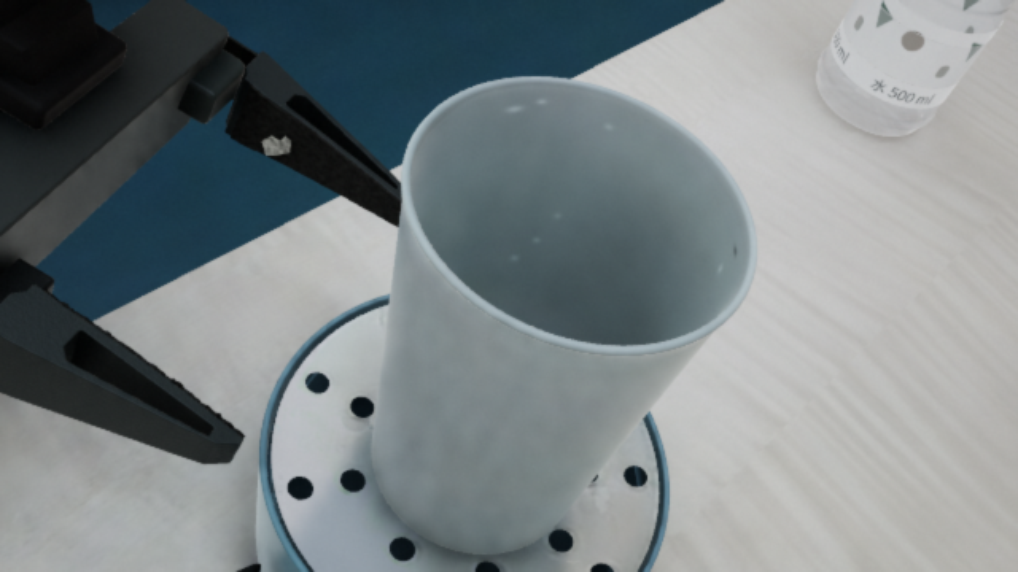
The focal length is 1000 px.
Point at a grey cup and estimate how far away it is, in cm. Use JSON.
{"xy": [482, 447], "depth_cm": 21.8}
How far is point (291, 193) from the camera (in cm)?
80.5
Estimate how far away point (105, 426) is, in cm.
24.9
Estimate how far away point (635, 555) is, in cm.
27.7
